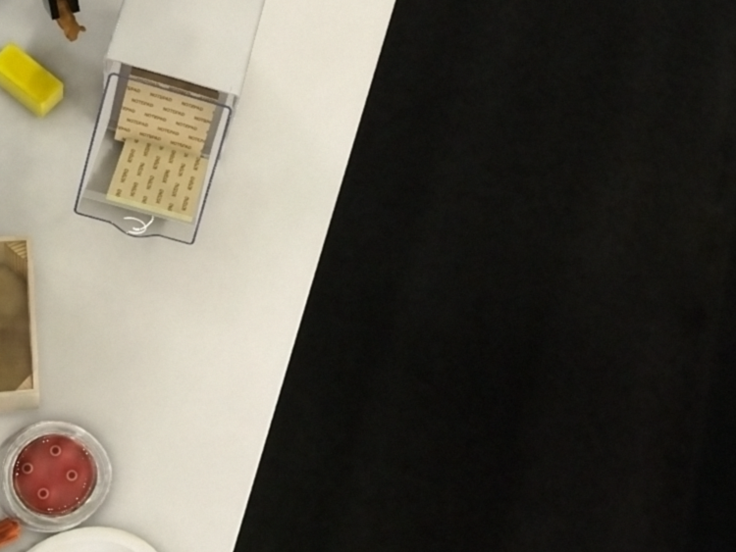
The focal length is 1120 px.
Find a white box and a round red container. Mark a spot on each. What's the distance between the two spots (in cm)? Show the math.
White box: at (205, 6), depth: about 92.8 cm
Round red container: at (36, 490), depth: about 90.7 cm
Difference in the image plane: about 42.0 cm
Depth difference = 92.8 - 90.7 = 2.1 cm
Straight-line distance = sqrt(difference in the image plane^2 + depth difference^2) = sqrt(42.0^2 + 2.1^2) = 42.1 cm
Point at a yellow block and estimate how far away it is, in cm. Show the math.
Pixel: (42, 87)
Edges: (12, 96), (39, 63)
Apparent size = sqrt((39 - 12)^2 + (96 - 63)^2) = 43 px
Physical size: about 3.9 cm
Distance = focal length * physical size / apparent size = 1120 * 3.9 / 43 = 101.6 cm
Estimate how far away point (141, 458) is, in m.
0.938
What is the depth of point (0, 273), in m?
0.954
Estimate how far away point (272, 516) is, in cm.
172.1
